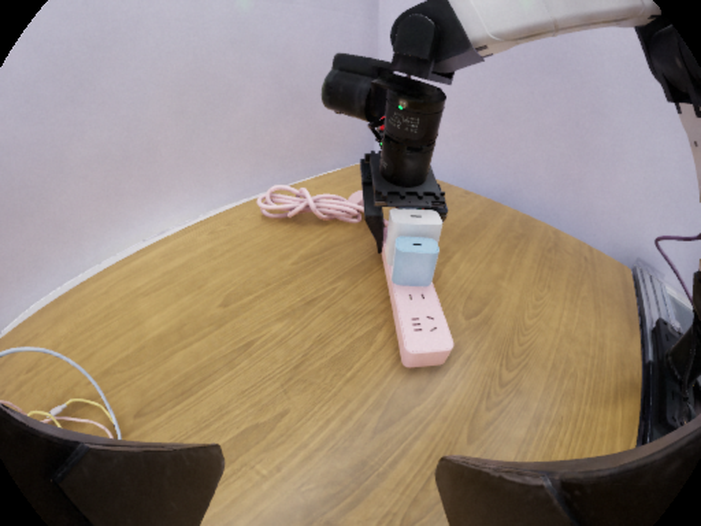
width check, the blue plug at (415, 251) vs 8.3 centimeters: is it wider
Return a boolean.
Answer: False
